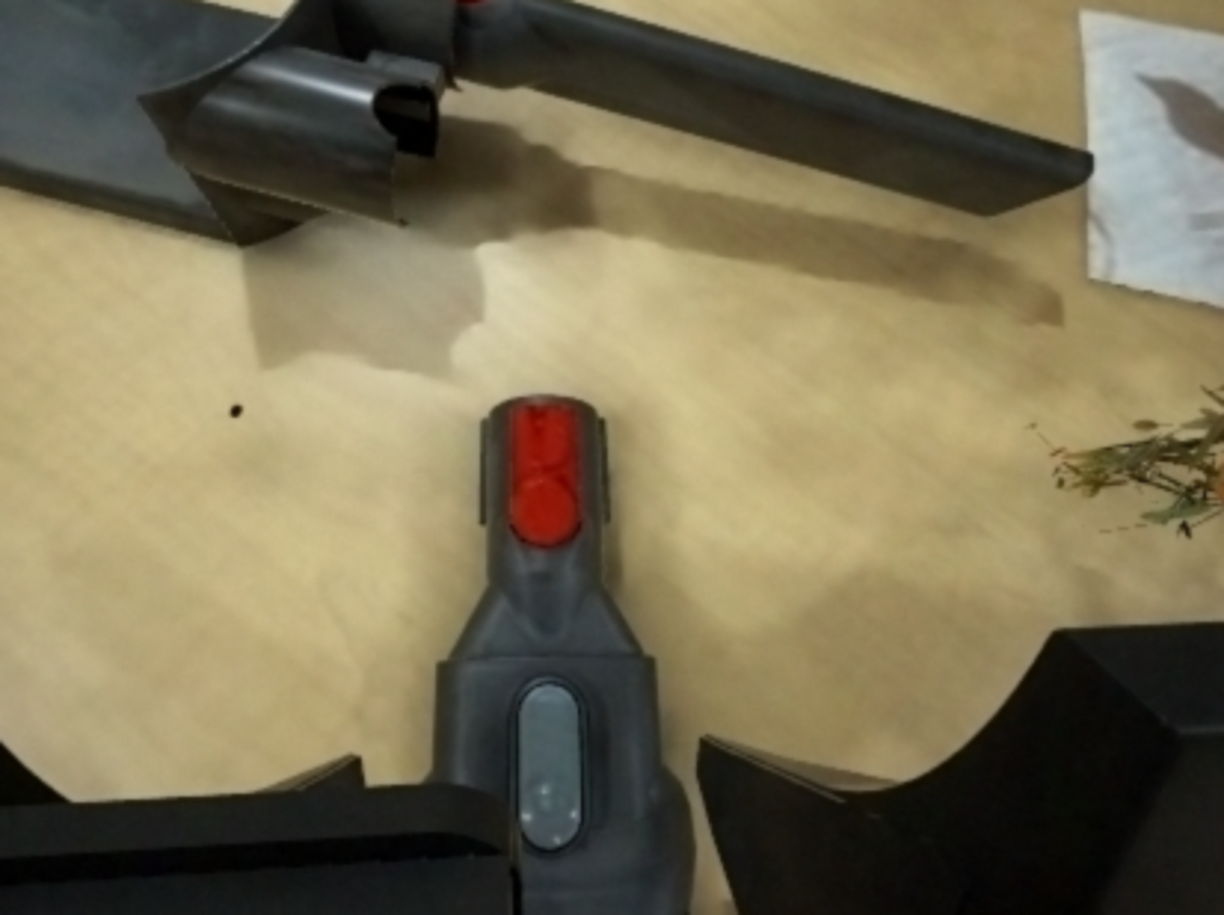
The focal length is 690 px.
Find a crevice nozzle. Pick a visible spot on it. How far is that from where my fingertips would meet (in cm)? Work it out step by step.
Where the fingertips would meet: pixel (533, 761), depth ~ 15.2 cm
Crevice nozzle: pixel (988, 176), depth ~ 23.3 cm
Forward = object depth - fingertip depth = 23.3 - 15.2 = 8.1 cm
Right of the fingertips ~ 14.8 cm
Down from the fingertips ~ -15.7 cm
Straight-line distance = sqrt(forward**2 + right**2 + down**2) = sqrt(8.1**2 + 14.8**2 + (-15.7)**2) = 23.0 cm
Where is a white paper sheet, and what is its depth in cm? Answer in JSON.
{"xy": [1192, 102], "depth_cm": 29.7}
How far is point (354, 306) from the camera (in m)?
0.249
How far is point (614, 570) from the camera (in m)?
0.222
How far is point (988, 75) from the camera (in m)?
0.299
